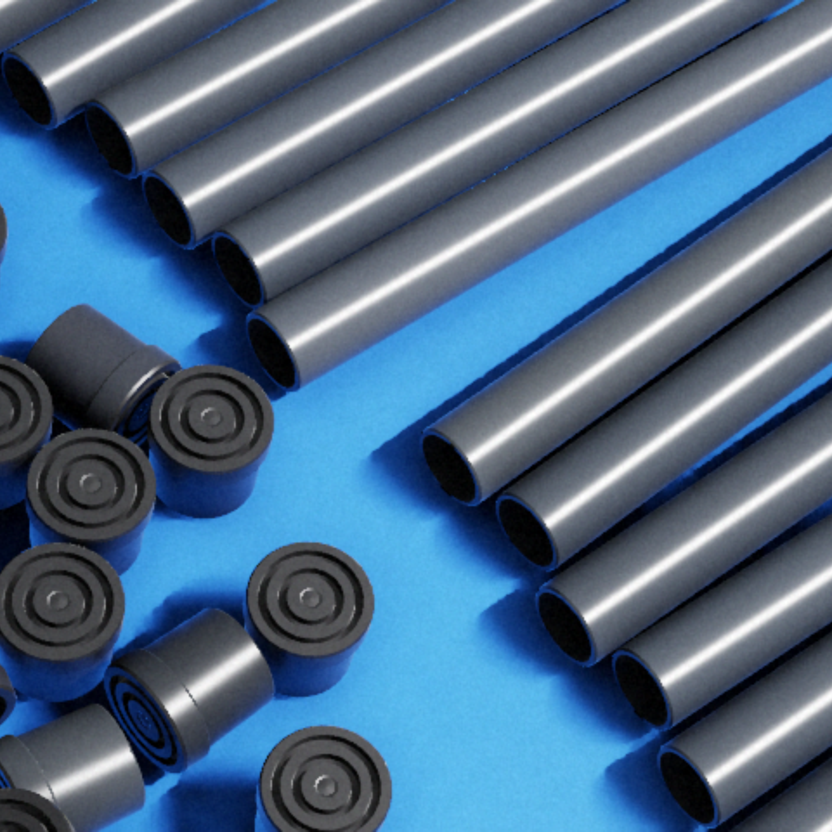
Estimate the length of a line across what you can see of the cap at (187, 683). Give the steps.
True size ~ 3.0 cm
Endpoints: (157, 638), (223, 736)
Size in pixels = sqrt((223 - 157)**2 + (736 - 638)**2) = 118 px
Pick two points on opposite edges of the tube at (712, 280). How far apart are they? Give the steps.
True size ~ 2.5 cm
Endpoints: (688, 246), (738, 316)
Size in pixels = sqrt((738 - 688)**2 + (316 - 246)**2) = 86 px
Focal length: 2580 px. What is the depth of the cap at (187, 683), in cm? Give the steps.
Distance = focal length * true size / size in pixels = 2580 * 3.0 / 118 = 65.6 cm
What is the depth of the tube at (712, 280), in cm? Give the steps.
Distance = focal length * true size / size in pixels = 2580 * 2.5 / 86 = 75.0 cm
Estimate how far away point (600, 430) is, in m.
0.707
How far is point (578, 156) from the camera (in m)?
0.745
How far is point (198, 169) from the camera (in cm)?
71.6
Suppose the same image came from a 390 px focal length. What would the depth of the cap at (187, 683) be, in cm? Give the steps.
Distance = focal length * true size / size in pixels = 390 * 3.0 / 118 = 9.9 cm
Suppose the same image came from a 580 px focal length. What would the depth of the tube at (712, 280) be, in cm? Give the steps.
Distance = focal length * true size / size in pixels = 580 * 2.5 / 86 = 16.9 cm
